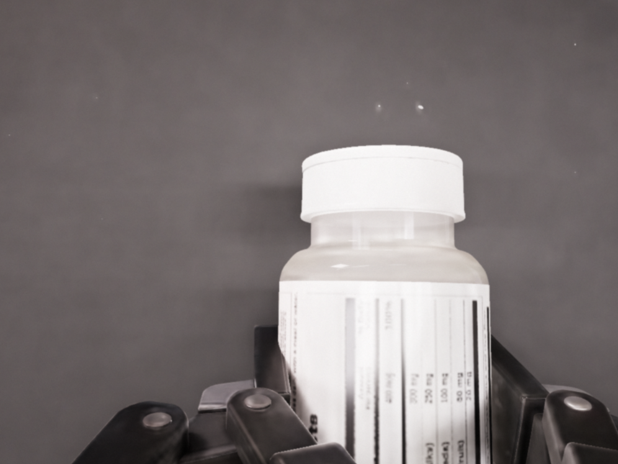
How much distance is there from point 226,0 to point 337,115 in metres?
0.050

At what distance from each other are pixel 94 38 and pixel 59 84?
1.7cm

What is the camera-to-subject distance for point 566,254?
19.8cm

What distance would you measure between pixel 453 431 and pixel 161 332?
0.089m

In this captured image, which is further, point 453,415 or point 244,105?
point 244,105

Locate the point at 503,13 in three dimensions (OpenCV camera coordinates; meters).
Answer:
(0.062, -0.070, 0.201)

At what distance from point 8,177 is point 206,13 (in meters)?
0.077

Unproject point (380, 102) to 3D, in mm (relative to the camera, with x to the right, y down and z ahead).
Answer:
(22, -40, 195)

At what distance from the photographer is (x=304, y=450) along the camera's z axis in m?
0.097

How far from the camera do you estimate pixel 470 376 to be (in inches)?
5.32

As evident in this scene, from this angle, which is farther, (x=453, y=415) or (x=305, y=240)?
(x=305, y=240)

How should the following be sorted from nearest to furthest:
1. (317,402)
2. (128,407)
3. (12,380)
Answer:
(128,407), (317,402), (12,380)

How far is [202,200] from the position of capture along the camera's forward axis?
0.186 meters

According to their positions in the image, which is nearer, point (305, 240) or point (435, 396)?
point (435, 396)

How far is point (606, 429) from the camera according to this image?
117mm

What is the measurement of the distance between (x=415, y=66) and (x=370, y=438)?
0.386 ft

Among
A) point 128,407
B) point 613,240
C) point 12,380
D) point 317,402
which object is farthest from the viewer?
point 613,240

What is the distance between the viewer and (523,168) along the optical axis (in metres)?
0.198

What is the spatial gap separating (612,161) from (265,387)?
138 mm

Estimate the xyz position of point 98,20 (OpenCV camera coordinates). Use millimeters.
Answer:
(-64, -65, 187)

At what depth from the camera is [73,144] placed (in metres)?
0.183

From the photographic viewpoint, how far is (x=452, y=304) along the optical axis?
13.4 centimetres

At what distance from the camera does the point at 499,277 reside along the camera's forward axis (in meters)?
0.195
